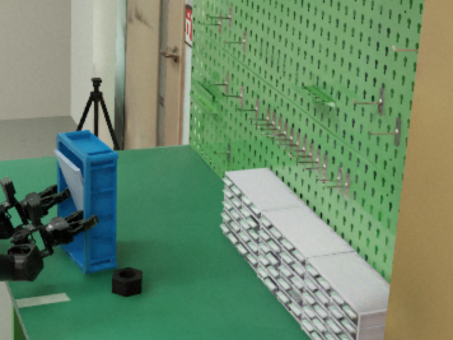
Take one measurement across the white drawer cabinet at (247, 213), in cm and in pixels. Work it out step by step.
True span ≈ 26.1 cm
Edge pixels: (230, 240), (275, 174)
Span in the image = sqrt((275 - 230)^2 + (240 - 174)^2) = 80 px
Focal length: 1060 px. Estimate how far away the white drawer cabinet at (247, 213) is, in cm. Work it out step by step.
Distance from the camera = focal length * true span / span in the image = 1060 * 26.1 / 80 = 345.8 cm
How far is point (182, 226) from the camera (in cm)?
361.5
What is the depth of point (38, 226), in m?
3.064
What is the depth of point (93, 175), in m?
3.148
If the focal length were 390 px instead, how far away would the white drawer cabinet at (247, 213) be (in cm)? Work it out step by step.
Distance from the camera = focal length * true span / span in the image = 390 * 26.1 / 80 = 127.2 cm
